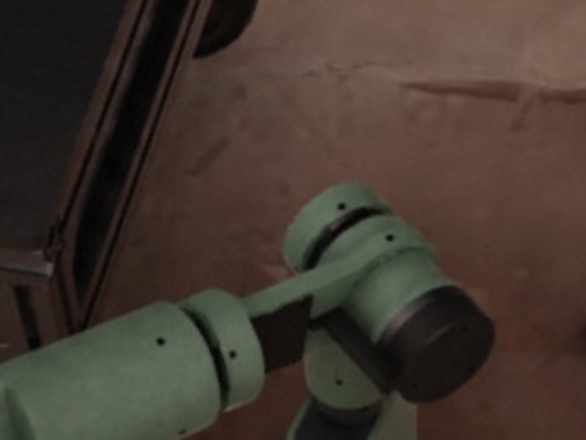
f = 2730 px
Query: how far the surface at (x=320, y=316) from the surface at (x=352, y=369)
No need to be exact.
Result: 0.1 metres
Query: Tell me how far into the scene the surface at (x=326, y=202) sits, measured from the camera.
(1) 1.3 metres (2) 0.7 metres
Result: 1
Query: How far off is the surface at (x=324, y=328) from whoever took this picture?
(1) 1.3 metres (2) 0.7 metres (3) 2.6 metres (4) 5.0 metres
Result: 1
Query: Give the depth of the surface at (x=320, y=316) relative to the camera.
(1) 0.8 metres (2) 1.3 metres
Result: 2
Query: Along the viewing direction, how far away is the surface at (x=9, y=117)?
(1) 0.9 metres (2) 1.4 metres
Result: 2
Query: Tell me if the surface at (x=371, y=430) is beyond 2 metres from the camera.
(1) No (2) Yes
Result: 1
